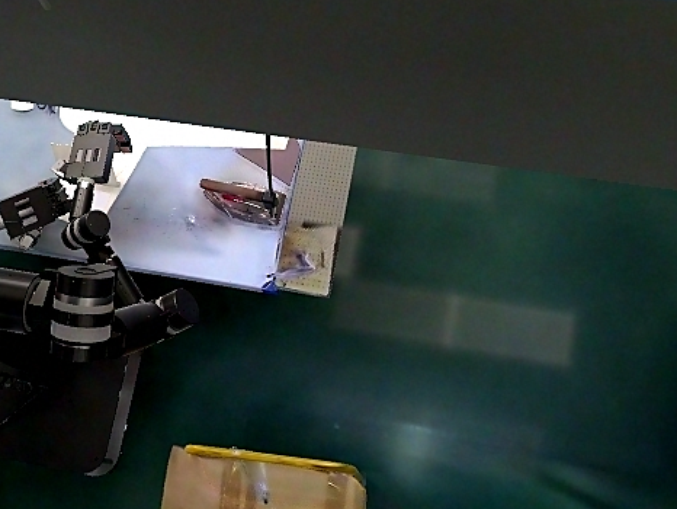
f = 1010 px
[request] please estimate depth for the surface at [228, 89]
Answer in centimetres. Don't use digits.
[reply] One hundred twelve centimetres
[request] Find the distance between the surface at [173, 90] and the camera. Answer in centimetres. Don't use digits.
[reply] One hundred twelve centimetres
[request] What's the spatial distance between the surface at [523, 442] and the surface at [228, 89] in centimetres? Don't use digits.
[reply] Two hundred fifty-one centimetres
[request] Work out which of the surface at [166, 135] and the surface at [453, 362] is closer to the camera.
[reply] The surface at [166, 135]
